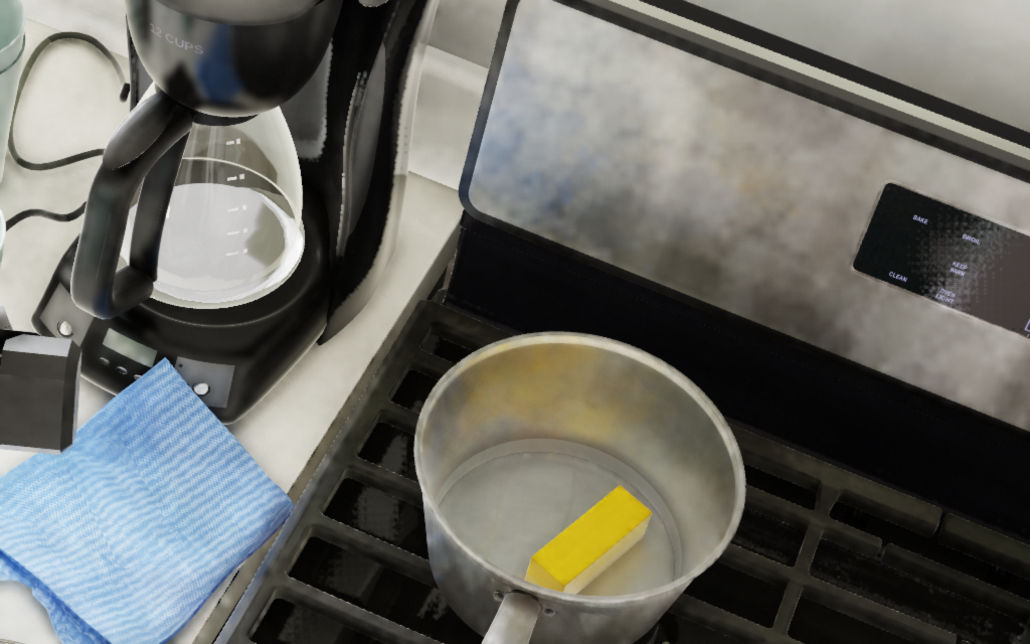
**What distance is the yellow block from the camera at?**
4 feet

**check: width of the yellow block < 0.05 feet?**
nope

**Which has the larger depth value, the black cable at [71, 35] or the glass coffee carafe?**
the black cable

